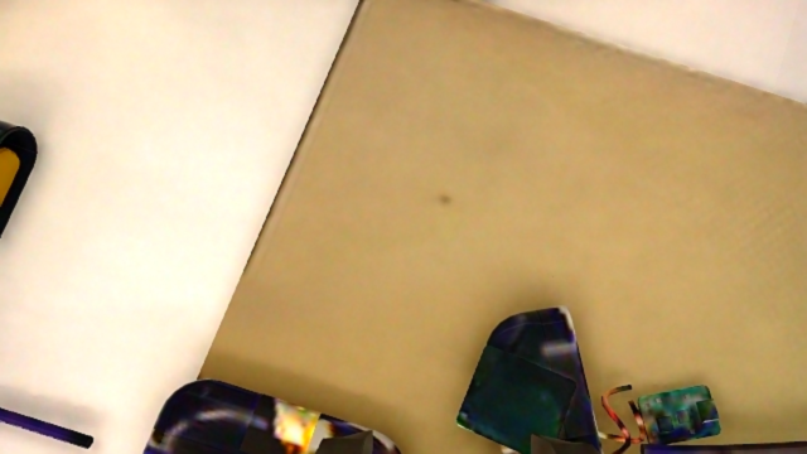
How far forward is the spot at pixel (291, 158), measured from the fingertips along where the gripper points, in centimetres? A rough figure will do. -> Approximately 8 cm.
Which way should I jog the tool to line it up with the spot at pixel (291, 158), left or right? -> Left.
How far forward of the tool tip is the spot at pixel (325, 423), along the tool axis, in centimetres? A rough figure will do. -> Approximately 4 cm.
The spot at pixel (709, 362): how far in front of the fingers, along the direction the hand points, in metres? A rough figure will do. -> Approximately 0.06 m.
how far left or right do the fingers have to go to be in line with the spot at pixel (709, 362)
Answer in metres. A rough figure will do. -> 0.11 m right.
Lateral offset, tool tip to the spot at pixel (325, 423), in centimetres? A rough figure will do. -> 5 cm left.
